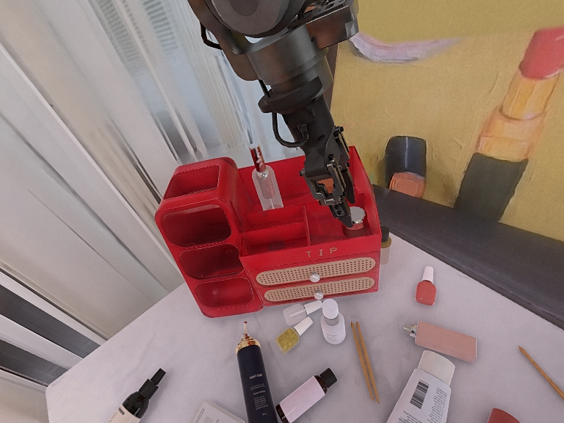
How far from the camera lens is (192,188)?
51.5cm

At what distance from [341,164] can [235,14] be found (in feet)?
0.709

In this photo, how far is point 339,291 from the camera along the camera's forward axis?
0.492m

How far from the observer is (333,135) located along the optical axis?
1.108 ft

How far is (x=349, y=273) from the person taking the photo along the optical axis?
45.5 cm

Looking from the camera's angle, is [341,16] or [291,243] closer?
[341,16]

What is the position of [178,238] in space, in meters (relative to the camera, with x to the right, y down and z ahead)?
(-0.182, 0.047, 0.482)

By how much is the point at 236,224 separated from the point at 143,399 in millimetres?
324

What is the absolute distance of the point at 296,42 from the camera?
23.4 centimetres

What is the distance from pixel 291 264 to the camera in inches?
17.18

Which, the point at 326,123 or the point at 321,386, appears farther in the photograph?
the point at 321,386

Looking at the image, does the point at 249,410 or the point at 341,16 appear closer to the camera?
the point at 341,16

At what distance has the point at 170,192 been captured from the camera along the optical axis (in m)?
0.475

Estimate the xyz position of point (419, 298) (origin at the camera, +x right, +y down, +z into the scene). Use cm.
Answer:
(24.3, 15.3, 48.5)

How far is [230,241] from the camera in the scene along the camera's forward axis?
454mm

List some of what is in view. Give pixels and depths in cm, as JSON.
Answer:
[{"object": "pink-labeled brown bottle", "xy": [318, 390], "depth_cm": 40.8}, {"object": "small pink bottle", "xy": [452, 341], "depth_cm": 42.1}, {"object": "red nail polish bottle", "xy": [428, 291], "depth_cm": 48.7}, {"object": "clear bottle", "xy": [268, 191], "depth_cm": 47.5}, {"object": "thin brown stick", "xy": [355, 338], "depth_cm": 47.0}, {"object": "navy bottle", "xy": [255, 388], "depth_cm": 41.4}]

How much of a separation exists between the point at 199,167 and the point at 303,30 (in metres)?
0.315

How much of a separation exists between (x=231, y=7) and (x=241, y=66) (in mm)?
62
